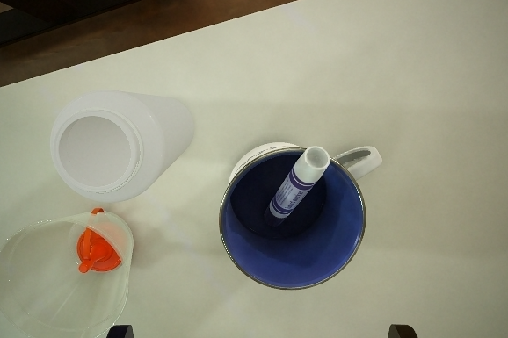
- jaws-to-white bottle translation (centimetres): left by 4.9, then up by 5.1, then forward by 5.5
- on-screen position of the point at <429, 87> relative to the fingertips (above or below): above
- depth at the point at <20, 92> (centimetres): 31.9
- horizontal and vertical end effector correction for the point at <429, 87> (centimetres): right by 15.4, then up by 4.2
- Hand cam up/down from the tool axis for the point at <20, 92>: up
